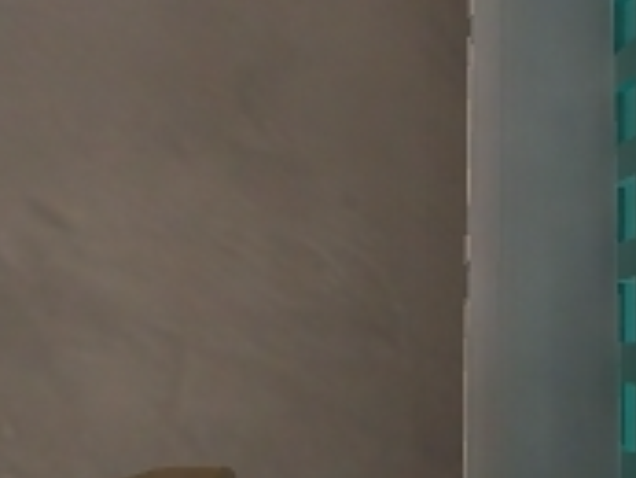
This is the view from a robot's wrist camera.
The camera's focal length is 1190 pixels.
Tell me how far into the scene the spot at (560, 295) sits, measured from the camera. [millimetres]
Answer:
Approximately 99 millimeters
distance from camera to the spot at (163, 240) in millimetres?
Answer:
Approximately 200 millimeters
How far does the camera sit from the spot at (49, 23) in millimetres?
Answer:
Approximately 199 millimeters
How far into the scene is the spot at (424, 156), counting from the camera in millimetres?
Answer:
Approximately 213 millimeters
